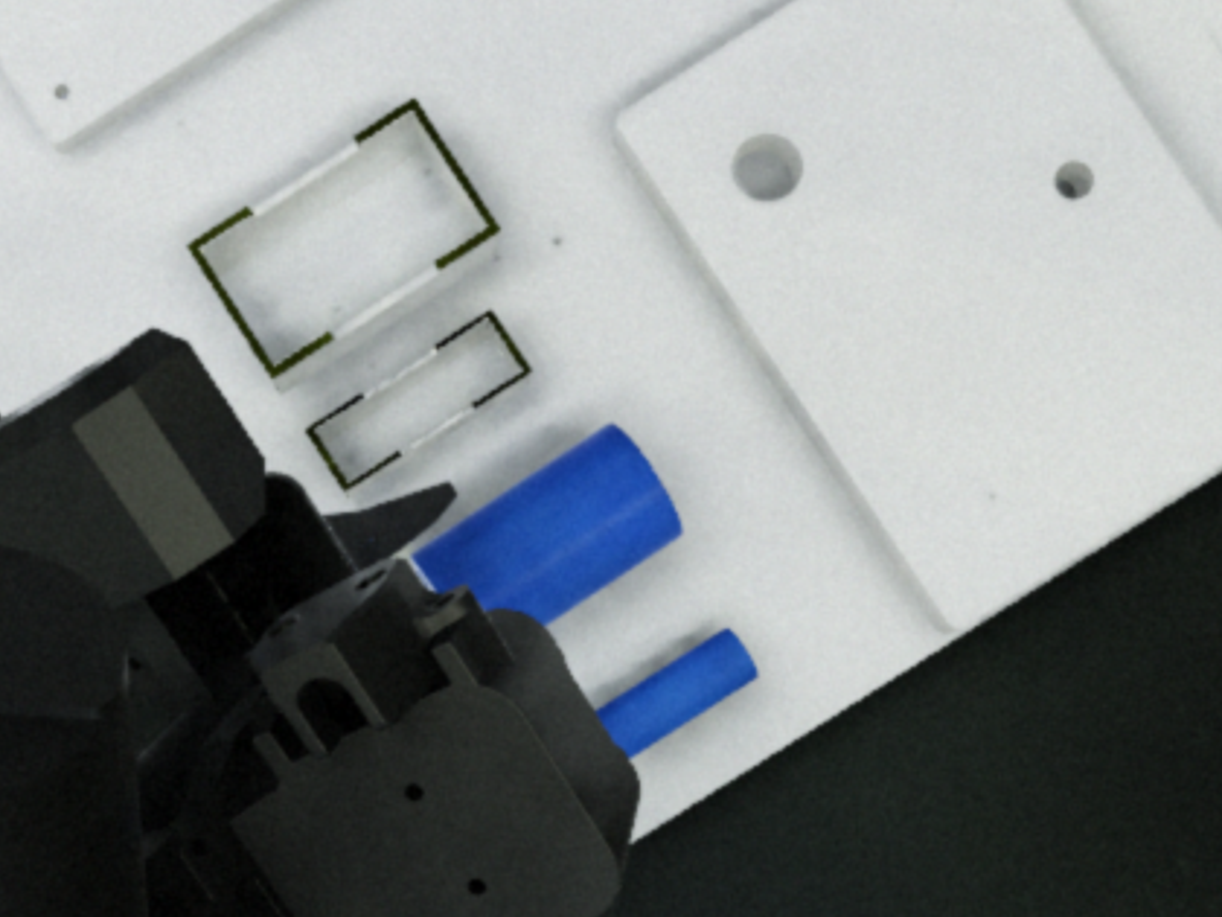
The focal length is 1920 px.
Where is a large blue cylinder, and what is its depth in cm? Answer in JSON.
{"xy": [557, 537], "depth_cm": 44.8}
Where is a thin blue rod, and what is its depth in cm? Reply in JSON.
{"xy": [691, 671], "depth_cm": 46.3}
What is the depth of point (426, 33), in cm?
48.7
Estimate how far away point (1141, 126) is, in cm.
46.1
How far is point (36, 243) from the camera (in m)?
0.492
